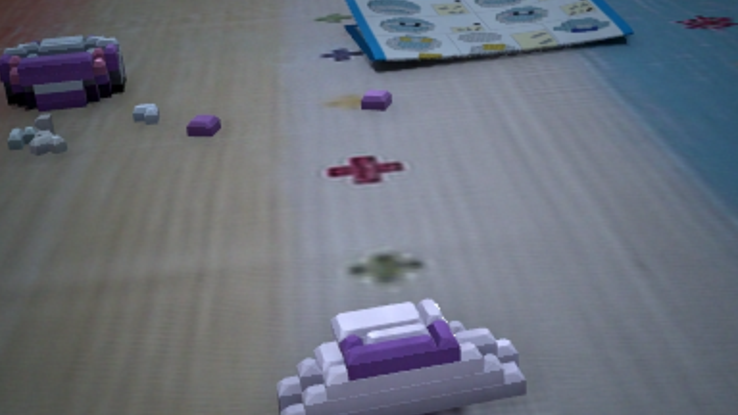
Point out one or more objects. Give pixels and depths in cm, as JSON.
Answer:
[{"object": "blue edged instruction sheet", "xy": [402, 37], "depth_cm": 39.1}]

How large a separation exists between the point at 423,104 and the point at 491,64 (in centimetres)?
4.8

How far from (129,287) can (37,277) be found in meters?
0.024

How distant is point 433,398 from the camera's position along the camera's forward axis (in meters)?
0.184

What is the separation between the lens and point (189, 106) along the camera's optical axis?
13.91 inches

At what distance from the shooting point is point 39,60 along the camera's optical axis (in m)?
0.353

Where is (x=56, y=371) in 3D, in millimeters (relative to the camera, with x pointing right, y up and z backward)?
(-62, -32, -206)

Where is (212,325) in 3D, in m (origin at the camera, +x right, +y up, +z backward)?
(-0.033, -0.025, -0.218)

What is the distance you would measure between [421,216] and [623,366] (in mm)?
80

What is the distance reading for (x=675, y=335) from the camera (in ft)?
0.666

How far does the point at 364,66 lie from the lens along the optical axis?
15.11 inches

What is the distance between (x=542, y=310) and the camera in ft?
0.705

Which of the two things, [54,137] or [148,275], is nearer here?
[148,275]

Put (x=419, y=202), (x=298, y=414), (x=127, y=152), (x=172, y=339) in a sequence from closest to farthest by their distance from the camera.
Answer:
(x=298, y=414), (x=172, y=339), (x=419, y=202), (x=127, y=152)

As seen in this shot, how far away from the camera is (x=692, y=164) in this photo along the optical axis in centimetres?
28.0

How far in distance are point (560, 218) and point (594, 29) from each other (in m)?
0.159

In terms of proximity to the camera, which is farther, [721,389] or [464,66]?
[464,66]

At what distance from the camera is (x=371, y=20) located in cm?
40.6
